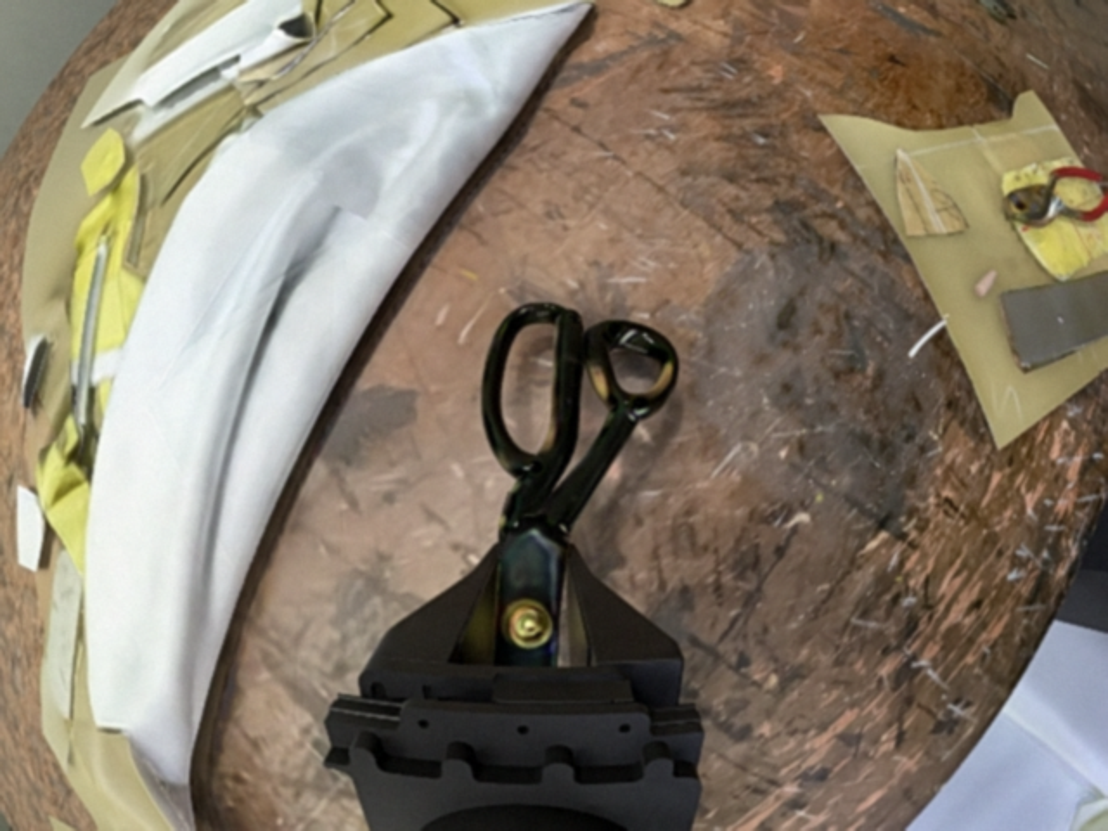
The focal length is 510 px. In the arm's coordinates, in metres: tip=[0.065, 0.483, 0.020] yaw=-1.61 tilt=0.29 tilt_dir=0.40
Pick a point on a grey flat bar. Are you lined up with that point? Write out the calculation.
Grey flat bar: at (1067, 305)
Where the gripper would land: (558, 540)
Offset right in the picture ≈ 0.352 m
Offset up in the picture ≈ 0.131 m
Picture right, in the arm's axes = (cos(yaw), sin(yaw)) = (cos(-1.61), sin(-1.61)) = (-0.039, -0.999)
Picture up, in the arm's axes = (-sin(yaw), cos(yaw)) = (0.999, -0.039)
Move = offset right * picture right + offset up * picture up = 0.352 * (-0.039, -0.999) + 0.131 * (0.999, -0.039) = (0.117, -0.357) m
Goal = tip + move = (0.065, 0.483) + (0.117, -0.357) = (0.182, 0.126) m
Length of the move = sqrt(0.117^2 + (-0.357)^2) = 0.376 m
Lined up (within 0.02 m)? 0.376 >= 0.02, so no
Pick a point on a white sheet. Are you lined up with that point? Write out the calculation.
White sheet: at (191, 516)
Where the gripper would land: (558, 540)
Offset right in the picture ≈ -0.214 m
Offset up in the picture ≈ 0.002 m
Picture right, in the arm's axes = (cos(yaw), sin(yaw)) = (cos(-1.61), sin(-1.61)) = (-0.039, -0.999)
Picture up, in the arm's axes = (-sin(yaw), cos(yaw)) = (0.999, -0.039)
Move = offset right * picture right + offset up * picture up = -0.214 * (-0.039, -0.999) + 0.002 * (0.999, -0.039) = (0.010, 0.214) m
Goal = tip + move = (0.065, 0.483) + (0.010, 0.214) = (0.075, 0.697) m
Length of the move = sqrt(0.010^2 + 0.214^2) = 0.214 m
Lined up (within 0.02 m)? 0.214 >= 0.02, so no
